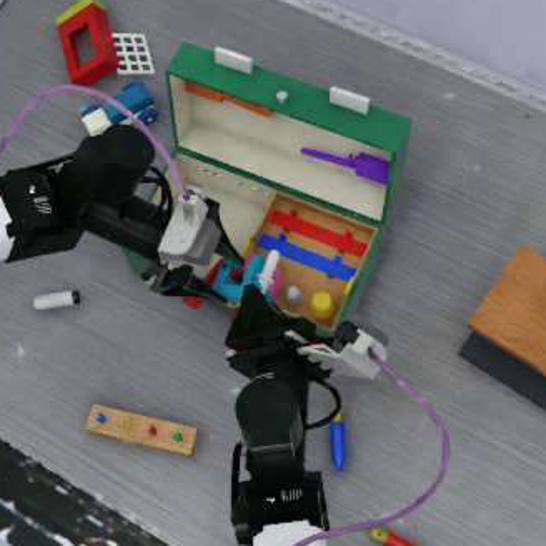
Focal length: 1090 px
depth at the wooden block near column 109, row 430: 1.3 metres
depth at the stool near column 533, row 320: 1.2 metres
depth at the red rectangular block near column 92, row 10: 1.5 metres
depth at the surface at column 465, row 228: 1.4 metres
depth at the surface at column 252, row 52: 1.5 metres
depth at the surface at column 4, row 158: 1.5 metres
